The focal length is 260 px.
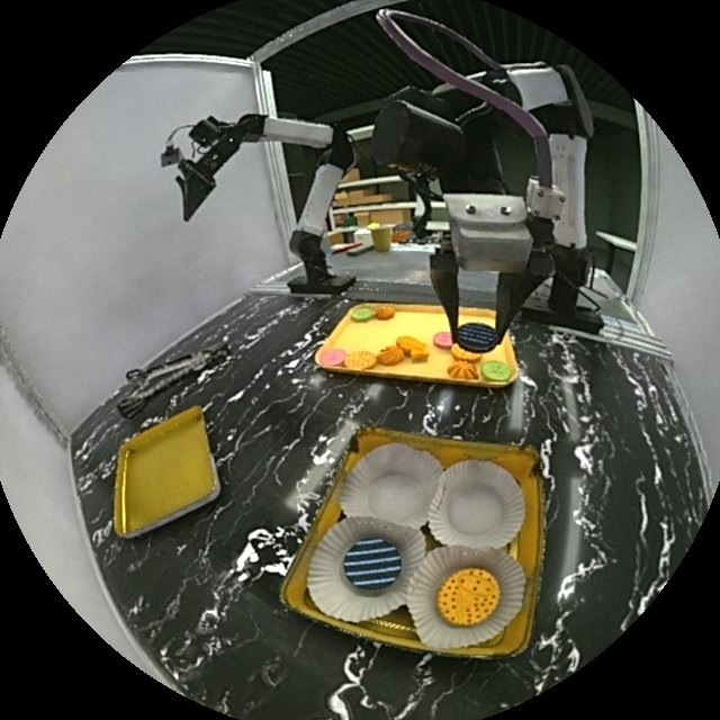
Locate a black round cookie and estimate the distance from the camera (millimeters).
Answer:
(485, 336), 249 millimeters

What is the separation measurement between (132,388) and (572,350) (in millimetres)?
913

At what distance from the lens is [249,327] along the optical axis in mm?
583

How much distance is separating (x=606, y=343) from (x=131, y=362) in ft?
3.75

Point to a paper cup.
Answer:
(495, 513)

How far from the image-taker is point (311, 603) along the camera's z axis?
5.73 inches

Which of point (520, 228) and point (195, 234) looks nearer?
point (520, 228)

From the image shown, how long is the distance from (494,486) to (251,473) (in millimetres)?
260

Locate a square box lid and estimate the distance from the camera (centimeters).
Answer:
(168, 479), 25.5 centimeters

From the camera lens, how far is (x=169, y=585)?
143mm

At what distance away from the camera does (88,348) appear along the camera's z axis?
413mm

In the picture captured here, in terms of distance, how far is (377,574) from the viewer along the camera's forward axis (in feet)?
0.51

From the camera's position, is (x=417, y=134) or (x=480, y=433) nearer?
(x=417, y=134)

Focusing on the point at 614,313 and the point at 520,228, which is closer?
the point at 520,228

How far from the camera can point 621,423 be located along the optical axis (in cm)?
21.7

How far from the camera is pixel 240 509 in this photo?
22.7 cm

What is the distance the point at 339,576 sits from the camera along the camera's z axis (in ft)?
0.54

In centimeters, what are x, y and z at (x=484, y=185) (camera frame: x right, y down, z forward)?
(10.2, -14.4, 16.5)

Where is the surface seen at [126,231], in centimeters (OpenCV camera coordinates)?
(-62.2, -34.3, 43.8)

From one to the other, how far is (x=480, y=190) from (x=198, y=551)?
0.43 metres
